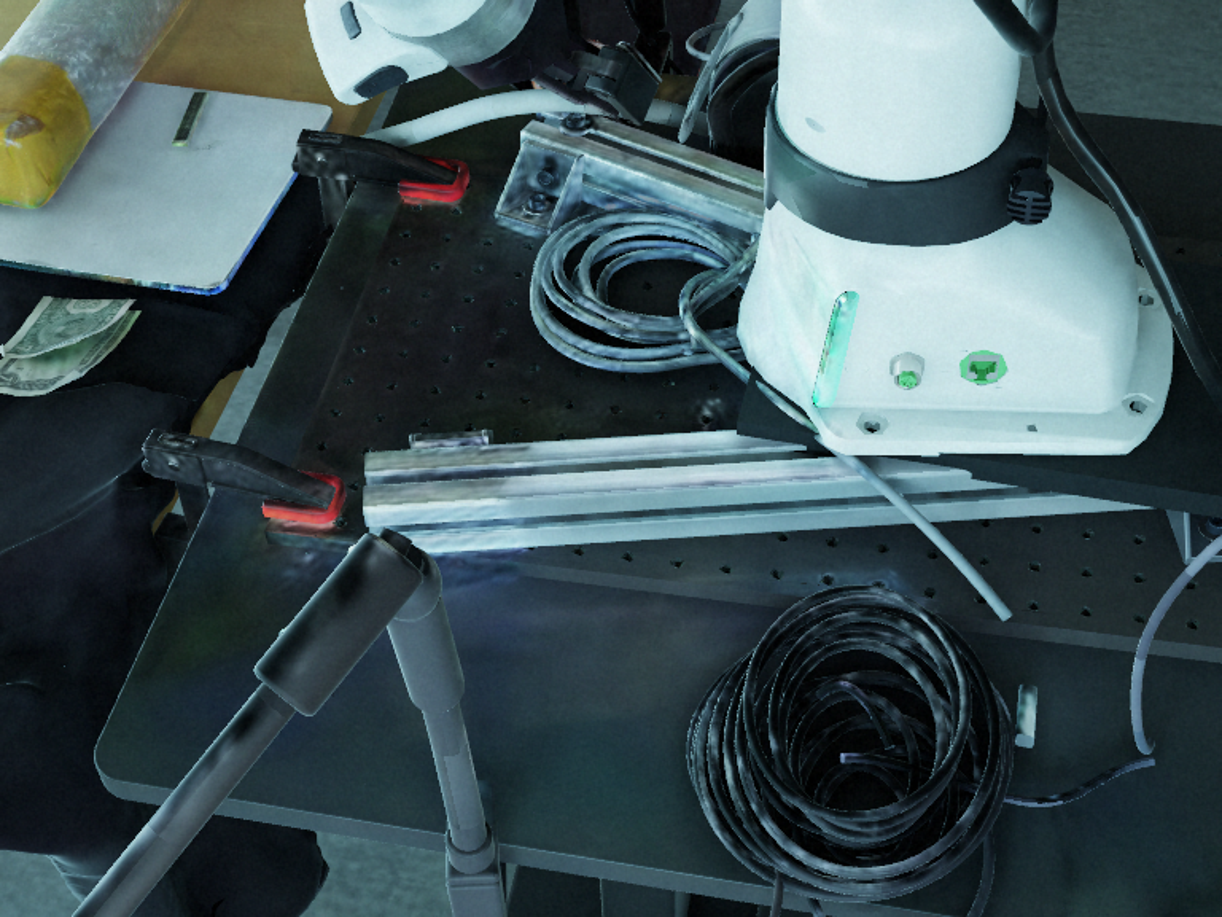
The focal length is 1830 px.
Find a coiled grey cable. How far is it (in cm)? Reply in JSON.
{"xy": [621, 226], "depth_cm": 108.5}
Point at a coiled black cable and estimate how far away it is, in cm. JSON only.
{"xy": [945, 850], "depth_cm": 79.1}
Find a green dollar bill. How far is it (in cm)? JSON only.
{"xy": [38, 347], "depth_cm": 108.1}
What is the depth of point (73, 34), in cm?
120.5
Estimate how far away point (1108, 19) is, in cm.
253.4
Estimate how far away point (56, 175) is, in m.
1.167
